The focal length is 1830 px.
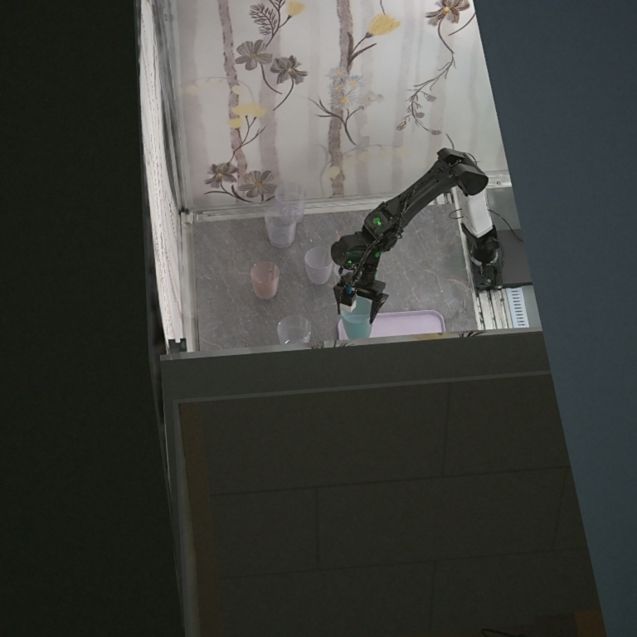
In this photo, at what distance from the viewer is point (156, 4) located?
4.35 m

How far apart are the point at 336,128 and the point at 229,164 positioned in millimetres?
303

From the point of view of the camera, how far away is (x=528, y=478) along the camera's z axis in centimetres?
367.9

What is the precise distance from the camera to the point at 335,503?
3.69 m

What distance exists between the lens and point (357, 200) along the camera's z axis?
16.196 ft

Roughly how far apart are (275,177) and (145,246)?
135.8cm

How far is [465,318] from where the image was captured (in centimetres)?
466.0

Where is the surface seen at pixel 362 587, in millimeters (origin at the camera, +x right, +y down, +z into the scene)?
(94, 584, 3962)

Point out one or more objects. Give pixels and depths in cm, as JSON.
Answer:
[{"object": "frosted clear glass", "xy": [323, 267], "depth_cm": 474.9}, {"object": "pink glass", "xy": [268, 270], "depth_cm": 469.9}]

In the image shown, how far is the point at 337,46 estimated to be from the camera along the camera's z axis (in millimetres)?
4546

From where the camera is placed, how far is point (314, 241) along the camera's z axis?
482.2cm

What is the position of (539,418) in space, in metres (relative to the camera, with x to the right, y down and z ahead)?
(0.425, 0.192, 3.513)

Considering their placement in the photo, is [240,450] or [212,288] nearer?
[240,450]

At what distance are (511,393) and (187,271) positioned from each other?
154.3cm

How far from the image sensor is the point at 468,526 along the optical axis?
380.1 cm

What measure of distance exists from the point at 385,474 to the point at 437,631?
68.0 centimetres

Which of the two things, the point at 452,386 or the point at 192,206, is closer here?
the point at 452,386

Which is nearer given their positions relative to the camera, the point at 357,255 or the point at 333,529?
the point at 333,529
